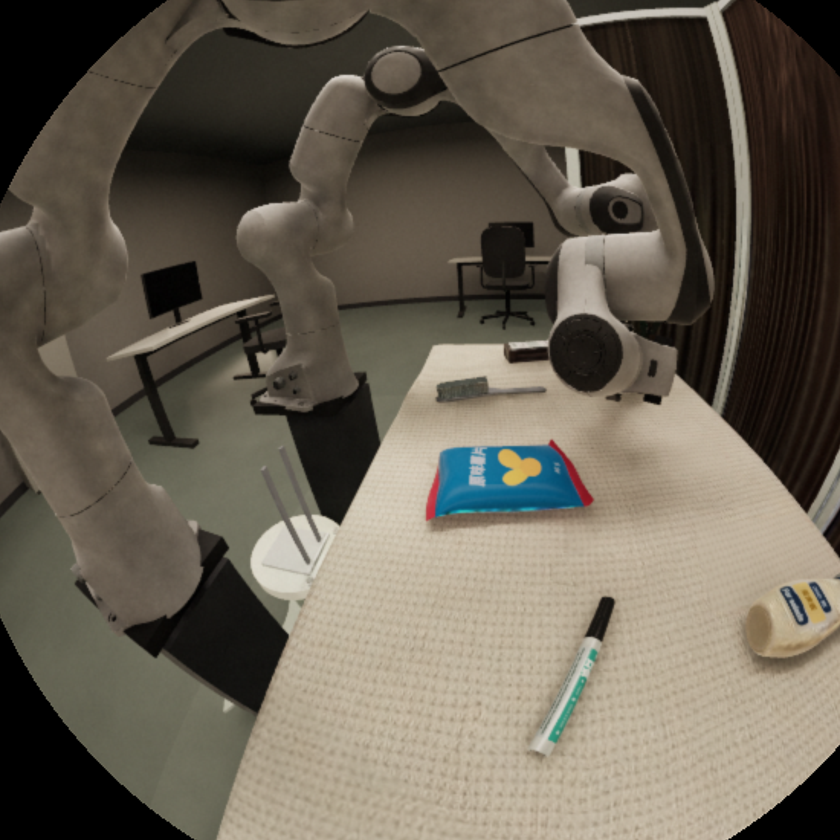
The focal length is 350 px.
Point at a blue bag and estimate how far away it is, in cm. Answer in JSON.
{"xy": [455, 487], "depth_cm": 36.6}
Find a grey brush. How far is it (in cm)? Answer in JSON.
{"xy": [445, 388], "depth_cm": 61.8}
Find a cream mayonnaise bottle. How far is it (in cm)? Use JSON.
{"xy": [802, 602], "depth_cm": 16.1}
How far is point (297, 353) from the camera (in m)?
0.600
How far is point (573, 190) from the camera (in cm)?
54.1
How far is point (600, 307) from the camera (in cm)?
28.7
